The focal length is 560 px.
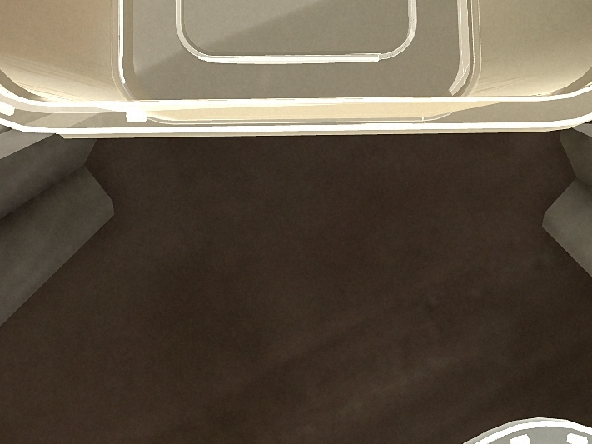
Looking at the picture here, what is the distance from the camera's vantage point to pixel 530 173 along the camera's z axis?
135 millimetres

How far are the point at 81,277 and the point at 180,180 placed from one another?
0.108 feet

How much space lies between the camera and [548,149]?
0.445 ft

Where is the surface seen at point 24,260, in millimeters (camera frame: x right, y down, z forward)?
(-37, 5, 78)

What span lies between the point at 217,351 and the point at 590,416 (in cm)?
8.9

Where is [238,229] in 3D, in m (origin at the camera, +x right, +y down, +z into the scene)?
(-0.014, 0.002, 0.135)

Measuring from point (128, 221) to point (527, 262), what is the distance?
0.10 metres

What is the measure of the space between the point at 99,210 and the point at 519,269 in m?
0.09

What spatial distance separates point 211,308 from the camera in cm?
13.3

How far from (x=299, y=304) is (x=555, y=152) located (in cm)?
7.1

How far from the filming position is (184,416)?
131mm

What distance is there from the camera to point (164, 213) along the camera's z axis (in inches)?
5.35

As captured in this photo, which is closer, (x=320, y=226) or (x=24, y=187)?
(x=24, y=187)

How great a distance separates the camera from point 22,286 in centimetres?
7.5

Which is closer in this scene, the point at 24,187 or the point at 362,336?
the point at 24,187

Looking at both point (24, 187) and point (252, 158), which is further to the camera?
point (252, 158)

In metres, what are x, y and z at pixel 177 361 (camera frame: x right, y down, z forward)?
(-0.028, 0.033, 0.132)

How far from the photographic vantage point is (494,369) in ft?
0.43

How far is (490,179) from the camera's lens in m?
0.14

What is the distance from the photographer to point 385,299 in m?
0.13

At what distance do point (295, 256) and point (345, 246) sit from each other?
0.01m
